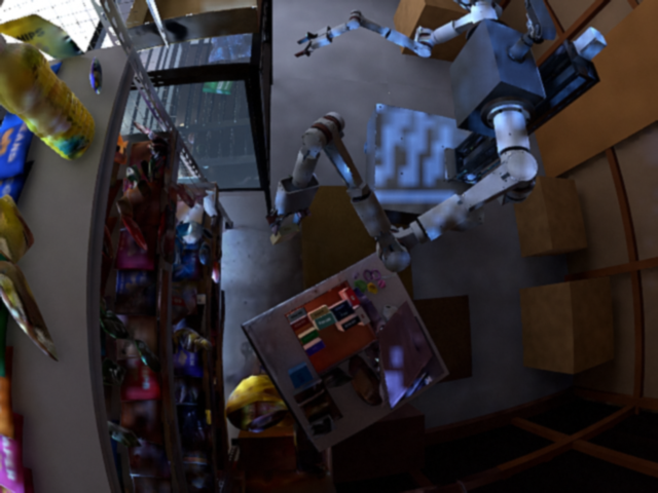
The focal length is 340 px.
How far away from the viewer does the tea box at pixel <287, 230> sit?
34 inches
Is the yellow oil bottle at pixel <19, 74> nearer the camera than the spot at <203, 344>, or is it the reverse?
The yellow oil bottle at pixel <19, 74>
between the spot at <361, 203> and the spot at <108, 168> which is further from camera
The spot at <361, 203>
